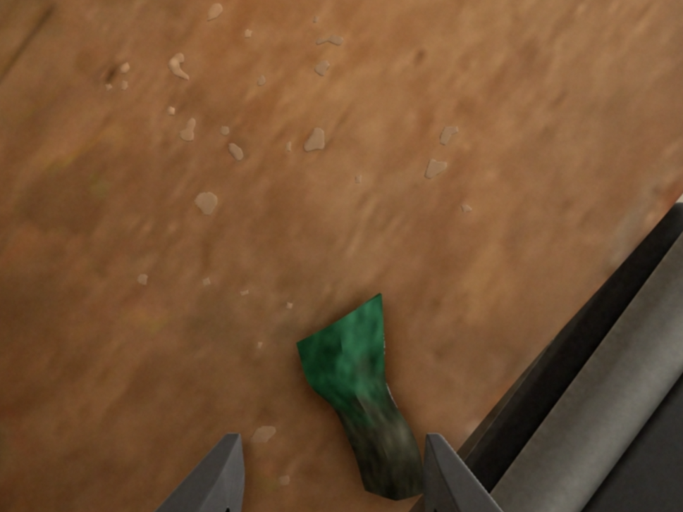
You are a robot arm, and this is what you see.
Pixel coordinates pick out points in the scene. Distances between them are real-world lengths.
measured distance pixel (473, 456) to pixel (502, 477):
0.063 meters
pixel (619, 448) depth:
0.420 meters
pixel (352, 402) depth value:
0.126 meters
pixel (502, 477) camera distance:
0.478 meters
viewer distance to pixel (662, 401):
0.418 meters
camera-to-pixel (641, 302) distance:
0.460 meters
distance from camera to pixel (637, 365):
0.431 meters
